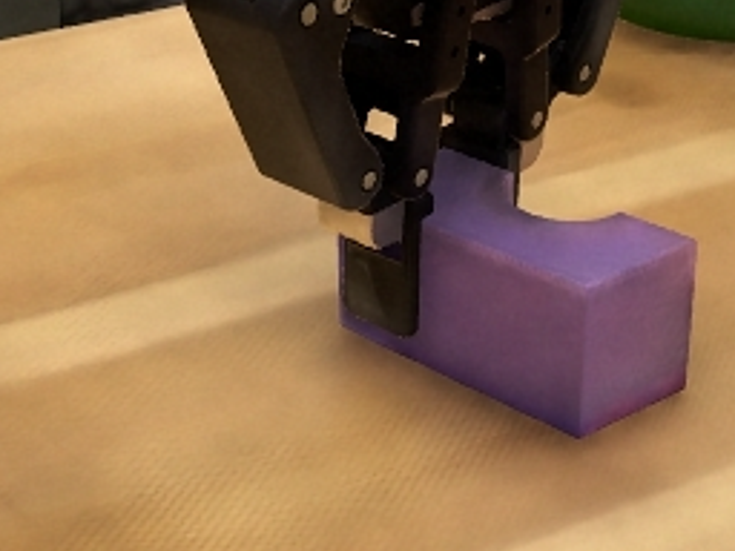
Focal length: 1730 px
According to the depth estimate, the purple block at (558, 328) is 38 cm from the camera.
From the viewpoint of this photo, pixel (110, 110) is 53 cm away.
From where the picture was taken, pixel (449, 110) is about 42 cm away.
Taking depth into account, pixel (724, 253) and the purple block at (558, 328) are 10 cm apart.
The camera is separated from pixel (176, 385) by 40 cm.
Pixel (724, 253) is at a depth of 46 cm.
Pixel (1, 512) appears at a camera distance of 36 cm.
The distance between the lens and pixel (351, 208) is 37 cm.
